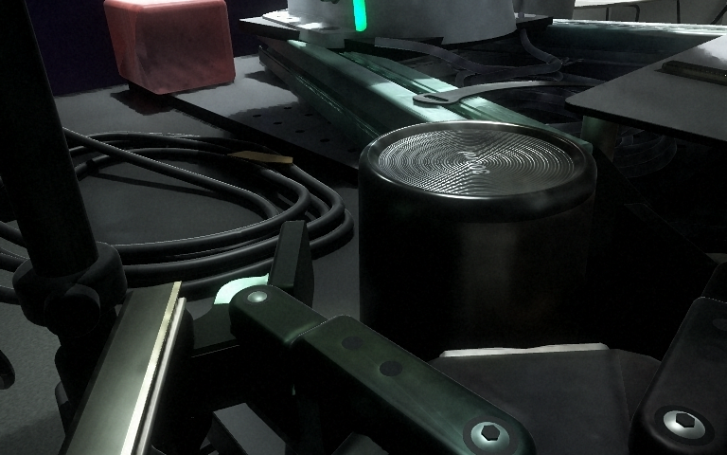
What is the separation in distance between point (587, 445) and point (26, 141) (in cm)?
12.2

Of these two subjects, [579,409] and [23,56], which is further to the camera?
[23,56]

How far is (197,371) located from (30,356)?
1.760 metres

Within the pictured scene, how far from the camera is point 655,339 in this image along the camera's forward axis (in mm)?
180

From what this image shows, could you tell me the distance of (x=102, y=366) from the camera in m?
0.090

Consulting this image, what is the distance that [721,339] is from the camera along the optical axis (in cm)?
8.8

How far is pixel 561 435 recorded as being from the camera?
80 millimetres

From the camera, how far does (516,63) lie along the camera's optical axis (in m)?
0.462

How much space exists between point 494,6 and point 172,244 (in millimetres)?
281

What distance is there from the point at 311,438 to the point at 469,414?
3.7cm

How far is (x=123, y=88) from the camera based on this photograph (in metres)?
0.520

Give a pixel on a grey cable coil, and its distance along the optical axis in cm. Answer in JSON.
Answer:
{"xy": [555, 63], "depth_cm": 32.8}

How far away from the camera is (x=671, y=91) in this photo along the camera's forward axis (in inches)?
8.74

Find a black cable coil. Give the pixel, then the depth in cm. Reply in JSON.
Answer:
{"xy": [253, 253], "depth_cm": 21.8}

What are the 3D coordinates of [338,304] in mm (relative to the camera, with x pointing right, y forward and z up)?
(-9, 204, -28)

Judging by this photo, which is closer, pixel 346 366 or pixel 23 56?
pixel 346 366

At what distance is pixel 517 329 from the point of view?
5.07 inches

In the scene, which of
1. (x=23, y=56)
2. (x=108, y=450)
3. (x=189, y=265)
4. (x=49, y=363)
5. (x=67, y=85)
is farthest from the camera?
(x=49, y=363)

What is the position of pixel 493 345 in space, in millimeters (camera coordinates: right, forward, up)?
(30, 130, -27)
